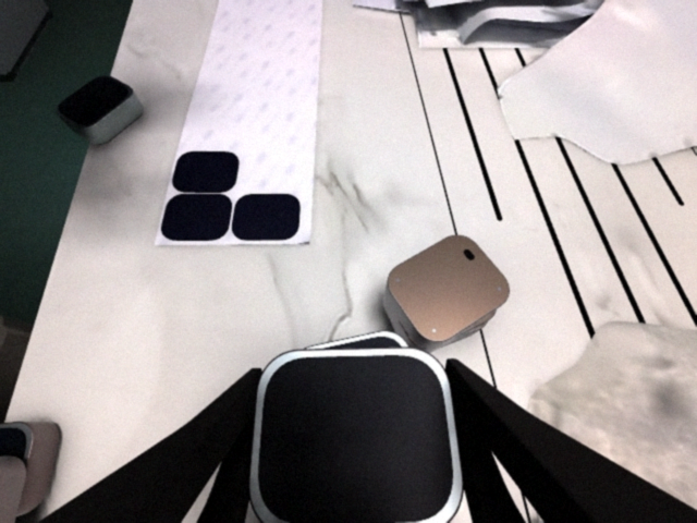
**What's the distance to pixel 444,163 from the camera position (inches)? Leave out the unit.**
11.5

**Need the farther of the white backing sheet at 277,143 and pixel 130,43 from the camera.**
pixel 130,43

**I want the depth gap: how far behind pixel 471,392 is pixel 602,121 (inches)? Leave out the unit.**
8.5

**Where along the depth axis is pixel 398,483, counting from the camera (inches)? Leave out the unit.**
3.5

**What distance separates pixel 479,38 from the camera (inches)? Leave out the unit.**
14.1

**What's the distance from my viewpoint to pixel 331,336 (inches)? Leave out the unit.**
9.1

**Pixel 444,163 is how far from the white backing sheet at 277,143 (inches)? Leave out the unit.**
5.7

